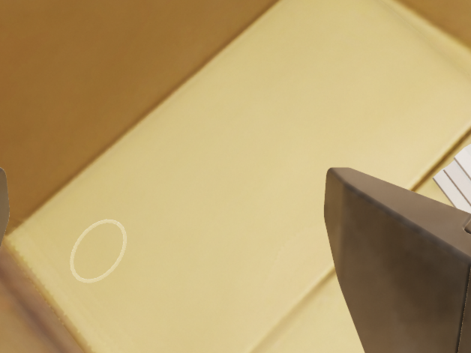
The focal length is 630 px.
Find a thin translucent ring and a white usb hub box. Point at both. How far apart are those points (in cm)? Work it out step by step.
Thin translucent ring: pixel (124, 243), depth ≈ 38.7 cm
White usb hub box: pixel (461, 204), depth ≈ 38.1 cm
Difference in the image plane ≈ 20.5 cm
Depth difference = 38.7 − 38.1 = 0.6 cm
Total distance = √(difference in the image plane² + depth difference²) = √(20.5² + 0.6²) = 20.5 cm
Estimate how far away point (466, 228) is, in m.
0.079
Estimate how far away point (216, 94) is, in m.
0.429
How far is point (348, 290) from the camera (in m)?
0.103
